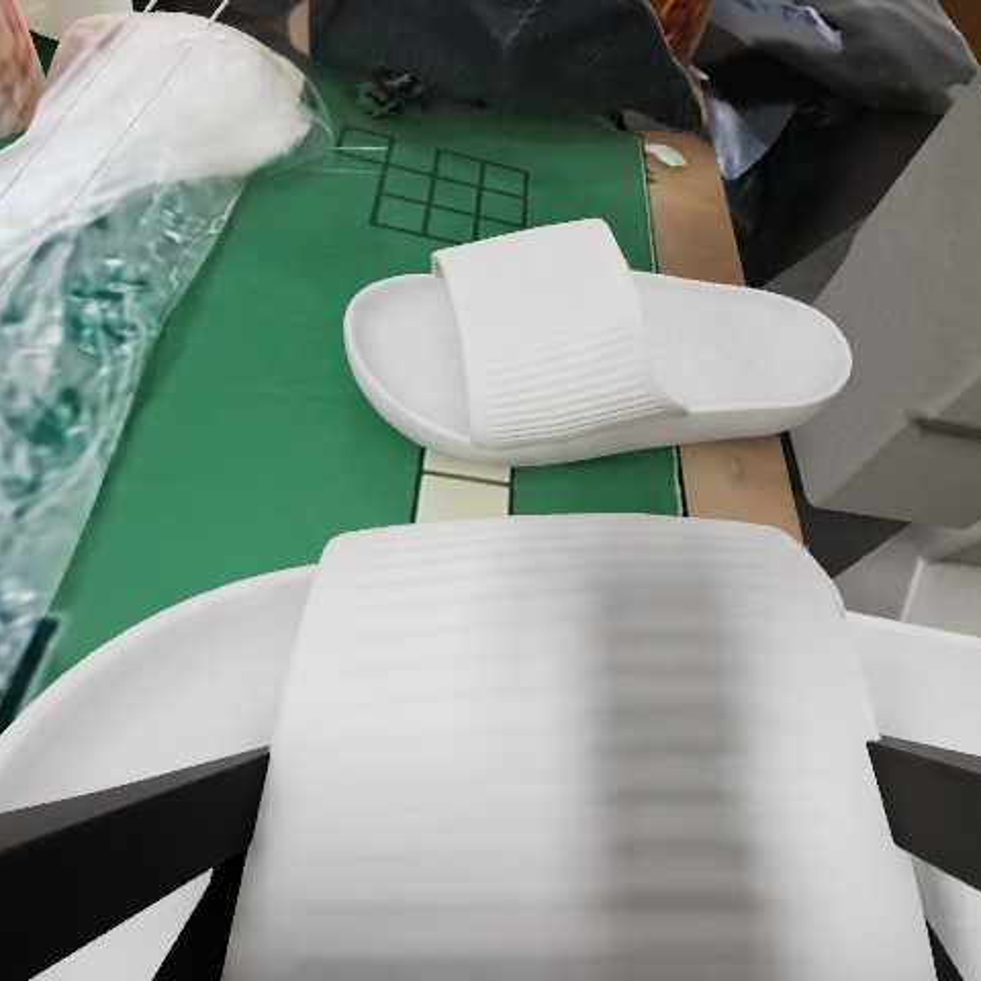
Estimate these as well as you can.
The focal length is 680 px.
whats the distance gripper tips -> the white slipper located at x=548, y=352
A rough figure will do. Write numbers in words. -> twenty centimetres
